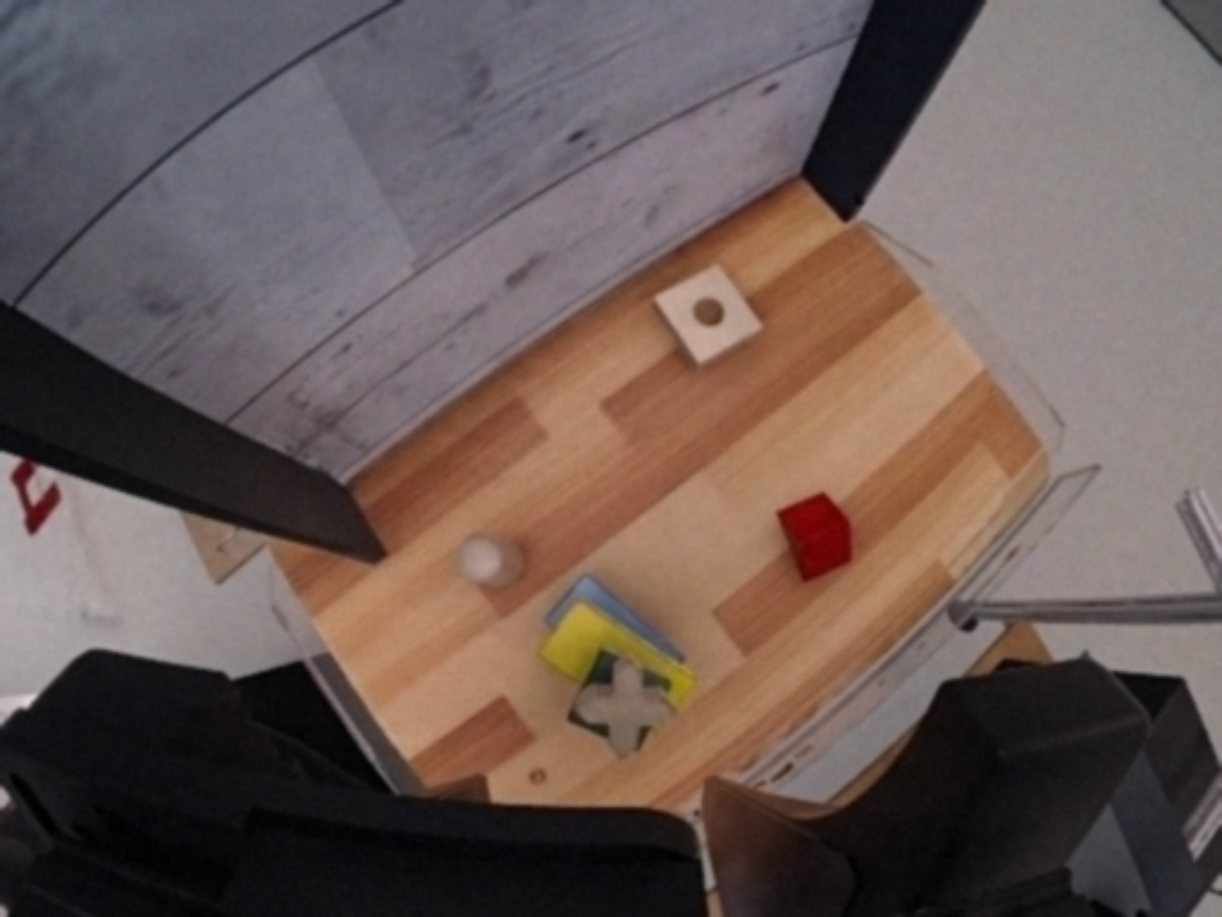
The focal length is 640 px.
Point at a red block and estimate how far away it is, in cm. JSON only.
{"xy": [815, 528], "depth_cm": 30.0}
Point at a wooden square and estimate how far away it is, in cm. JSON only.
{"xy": [695, 347], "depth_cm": 32.3}
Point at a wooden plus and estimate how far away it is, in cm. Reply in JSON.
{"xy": [609, 705], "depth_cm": 19.0}
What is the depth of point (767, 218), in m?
0.353
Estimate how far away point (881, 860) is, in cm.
5.3
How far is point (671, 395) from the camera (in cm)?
33.0
